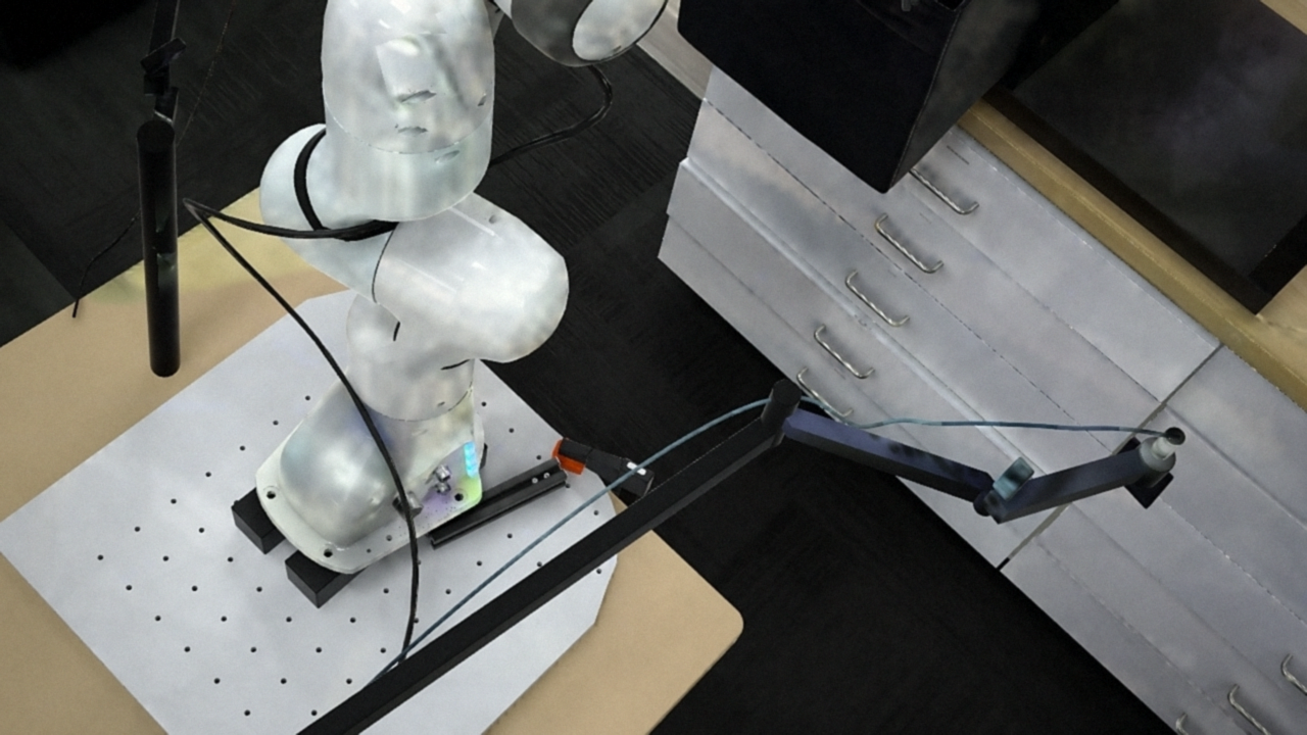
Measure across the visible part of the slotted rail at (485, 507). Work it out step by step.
Real span ≈ 15.1 cm
Edges: (428, 536), (562, 469)
Apparent span = sqrt((562 - 428)^2 + (536 - 469)^2) = 150 px
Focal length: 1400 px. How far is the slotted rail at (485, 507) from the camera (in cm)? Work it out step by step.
Distance from the camera = focal length * real span / apparent span = 1400 * 15.1 / 150 = 140.9 cm
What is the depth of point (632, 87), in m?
2.730
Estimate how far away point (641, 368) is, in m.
2.423
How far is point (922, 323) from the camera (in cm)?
198.1
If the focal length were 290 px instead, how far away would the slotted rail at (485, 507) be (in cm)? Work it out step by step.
Distance from the camera = focal length * real span / apparent span = 290 * 15.1 / 150 = 29.2 cm
